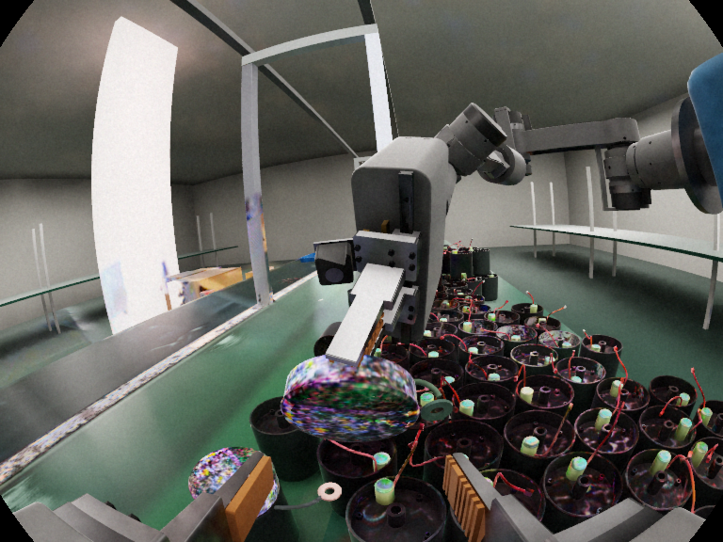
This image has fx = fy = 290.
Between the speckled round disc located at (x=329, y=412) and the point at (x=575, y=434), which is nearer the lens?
Looking at the point at (x=575, y=434) and the speckled round disc located at (x=329, y=412), what sits nearer the lens is the speckled round disc located at (x=329, y=412).
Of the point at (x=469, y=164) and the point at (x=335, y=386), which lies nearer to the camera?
Of the point at (x=469, y=164) and the point at (x=335, y=386), the shallower in depth is the point at (x=335, y=386).
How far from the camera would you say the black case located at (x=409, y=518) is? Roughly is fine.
The black case located at (x=409, y=518) lies at roughly 7 inches from the camera.
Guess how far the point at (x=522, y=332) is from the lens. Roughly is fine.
The distance between the lens and the point at (x=522, y=332) is 19 inches.
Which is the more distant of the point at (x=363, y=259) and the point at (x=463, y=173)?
Comparing how far the point at (x=363, y=259) and the point at (x=463, y=173) are from the camera, the farther is the point at (x=463, y=173).
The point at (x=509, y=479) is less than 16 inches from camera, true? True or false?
True
